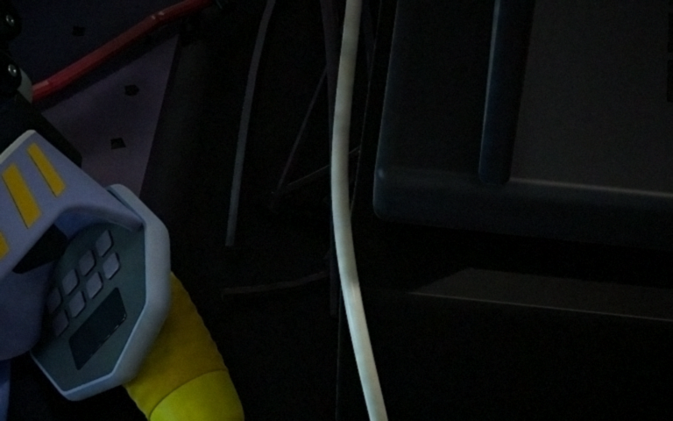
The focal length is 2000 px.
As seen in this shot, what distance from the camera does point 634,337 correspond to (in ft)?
1.92

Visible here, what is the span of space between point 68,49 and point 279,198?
0.336ft

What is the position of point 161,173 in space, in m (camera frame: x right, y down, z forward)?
(-0.064, -0.014, 0.733)

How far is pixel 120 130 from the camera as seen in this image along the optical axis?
72.9cm

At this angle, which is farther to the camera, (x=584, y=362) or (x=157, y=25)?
(x=157, y=25)

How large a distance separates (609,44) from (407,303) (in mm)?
98

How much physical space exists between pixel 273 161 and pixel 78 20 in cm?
9.5

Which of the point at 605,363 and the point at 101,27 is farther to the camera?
the point at 101,27

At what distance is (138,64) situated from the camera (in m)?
0.75

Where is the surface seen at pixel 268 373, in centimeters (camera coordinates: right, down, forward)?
(-2.3, 5.5, 68.3)

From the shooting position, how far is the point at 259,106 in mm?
753

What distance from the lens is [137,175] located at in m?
0.72

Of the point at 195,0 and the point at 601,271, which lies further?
the point at 195,0

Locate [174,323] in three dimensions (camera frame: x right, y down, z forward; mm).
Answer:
(-53, 37, 653)

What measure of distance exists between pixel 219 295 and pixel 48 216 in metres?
0.11

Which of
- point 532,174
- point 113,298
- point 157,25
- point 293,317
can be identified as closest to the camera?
point 532,174

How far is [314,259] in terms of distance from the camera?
711mm

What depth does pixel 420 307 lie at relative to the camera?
0.59m

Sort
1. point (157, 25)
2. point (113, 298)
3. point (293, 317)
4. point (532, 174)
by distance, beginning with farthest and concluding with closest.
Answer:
1. point (157, 25)
2. point (293, 317)
3. point (113, 298)
4. point (532, 174)

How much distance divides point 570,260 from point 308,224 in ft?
0.50

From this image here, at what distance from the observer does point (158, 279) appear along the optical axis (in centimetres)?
63.9

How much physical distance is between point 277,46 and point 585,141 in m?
0.22

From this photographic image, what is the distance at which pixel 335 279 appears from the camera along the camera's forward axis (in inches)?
27.27
